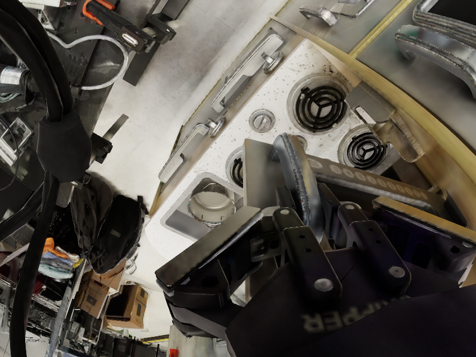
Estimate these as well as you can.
Robot, how far are your fingertips from the black cylinder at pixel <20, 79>? No need to be exact.
15 inches
Left or right: where is the grey cable at pixel <86, 38> relative to the jaws?
Left
Is the grey cable at pixel <86, 38> still farther away than 6.3 inches along the line the tool tip is pointing?
No
Which way, up or down in its own camera frame, should the end effector shift to point directly at the grey cable at pixel <86, 38>?
Up
